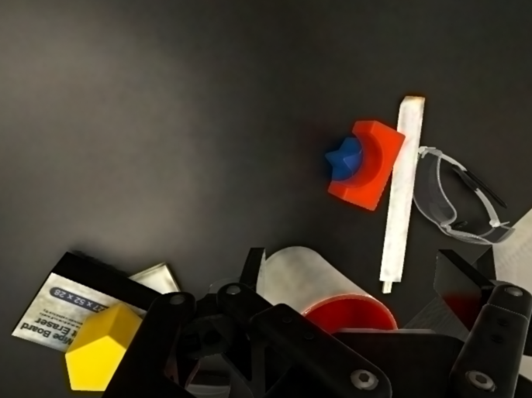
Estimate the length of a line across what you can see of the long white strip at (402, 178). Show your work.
Physical size ≈ 20.1 cm
Opposite edges: (388, 292), (413, 96)
Size in pixels = √((413 - 388)² + (292 - 96)²) = 198 px
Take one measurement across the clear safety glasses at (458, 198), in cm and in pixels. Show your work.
Physical size ≈ 6.5 cm
Opposite edges: (436, 224), (477, 177)
Size in pixels = √((477 - 436)² + (224 - 177)²) = 62 px
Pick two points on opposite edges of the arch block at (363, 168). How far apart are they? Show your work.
Physical size ≈ 6.0 cm
Opposite edges: (349, 201), (383, 124)
Size in pixels = √((383 - 349)² + (201 - 124)²) = 84 px
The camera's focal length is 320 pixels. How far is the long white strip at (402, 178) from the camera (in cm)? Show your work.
Depth = focal length · physical size / size in pixels = 320 · 20.1 / 198 = 32.5 cm
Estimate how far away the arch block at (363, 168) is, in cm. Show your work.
Depth = focal length · physical size / size in pixels = 320 · 6.0 / 84 = 22.9 cm
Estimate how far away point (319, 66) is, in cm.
27.5
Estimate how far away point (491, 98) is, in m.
0.333
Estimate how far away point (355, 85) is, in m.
0.288
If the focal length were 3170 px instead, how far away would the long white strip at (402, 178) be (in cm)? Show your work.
Depth = focal length · physical size / size in pixels = 3170 · 20.1 / 198 = 321.8 cm
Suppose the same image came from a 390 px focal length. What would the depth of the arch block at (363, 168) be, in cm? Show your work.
Depth = focal length · physical size / size in pixels = 390 · 6.0 / 84 = 27.9 cm
